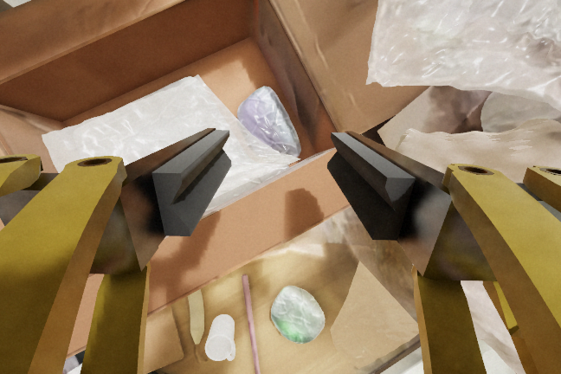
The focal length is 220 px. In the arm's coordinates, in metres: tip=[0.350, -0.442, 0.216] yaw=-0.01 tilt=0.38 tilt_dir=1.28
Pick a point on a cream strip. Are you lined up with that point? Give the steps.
Cream strip: at (199, 325)
Going straight down, the gripper lands at: (263, 163)
Gap right in the image ≈ -0.086 m
Gap up in the image ≈ -0.230 m
Image right, in the arm's axes = (cos(yaw), sin(yaw)) = (cos(-0.01), sin(-0.01)) = (1.000, -0.010)
Image up, in the arm's axes = (-sin(yaw), cos(yaw)) = (0.010, 1.000)
Move = gap right * image right + gap up * image up = -0.086 * (1.000, -0.010) + (-0.230) * (0.010, 1.000) = (-0.088, -0.229) m
Goal = tip + move = (0.350, -0.442) + (-0.088, -0.229) = (0.262, -0.671) m
Length of the move = sqrt((-0.088)^2 + (-0.229)^2) = 0.245 m
Lined up (within 0.02 m)? 0.245 >= 0.02, so no
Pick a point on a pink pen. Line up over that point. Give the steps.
Pink pen: at (252, 338)
Going straight down, the gripper lands at: (263, 163)
Gap right in the image ≈ -0.012 m
Gap up in the image ≈ -0.248 m
Image right, in the arm's axes = (cos(yaw), sin(yaw)) = (cos(-0.01), sin(-0.01)) = (1.000, -0.010)
Image up, in the arm's axes = (-sin(yaw), cos(yaw)) = (0.010, 1.000)
Move = gap right * image right + gap up * image up = -0.012 * (1.000, -0.010) + (-0.248) * (0.010, 1.000) = (-0.014, -0.248) m
Goal = tip + move = (0.350, -0.442) + (-0.014, -0.248) = (0.336, -0.690) m
Length of the move = sqrt((-0.014)^2 + (-0.248)^2) = 0.248 m
Already lined up (within 0.02 m)? 0.248 >= 0.02, so no
